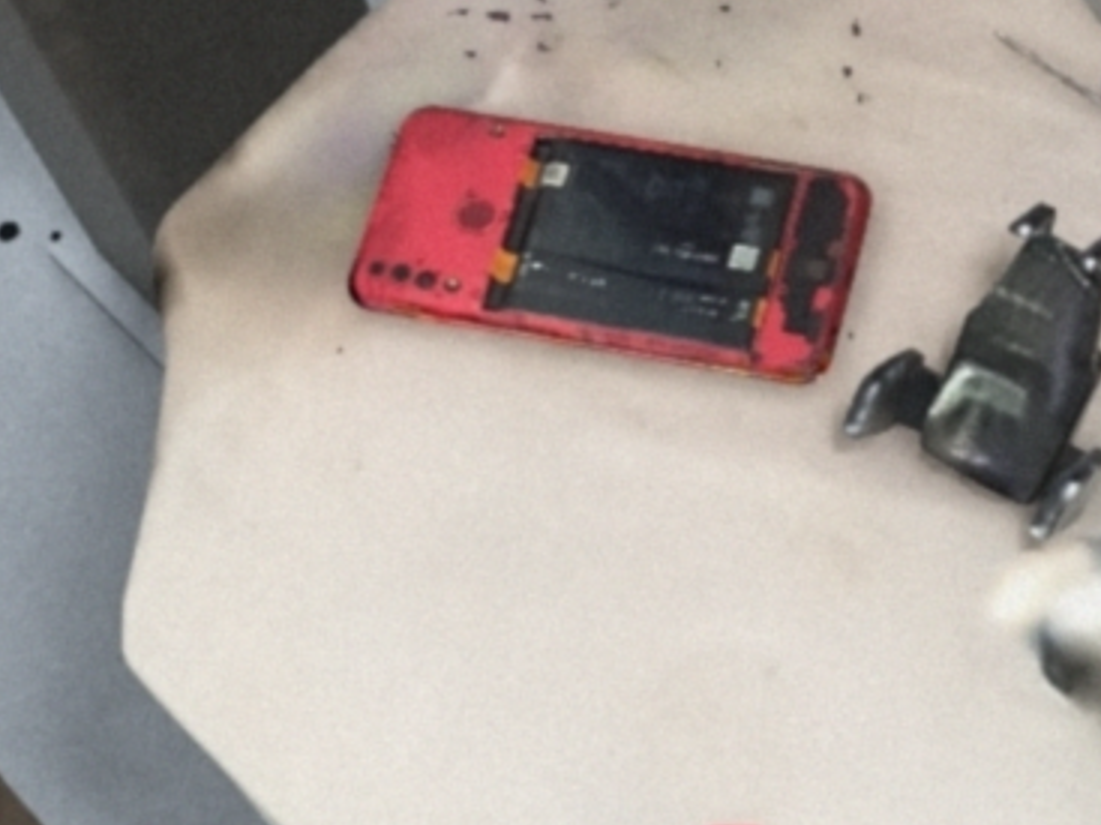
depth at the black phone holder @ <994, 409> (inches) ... 33.6
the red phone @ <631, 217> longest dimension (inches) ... 6.5
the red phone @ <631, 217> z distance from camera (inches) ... 36.4
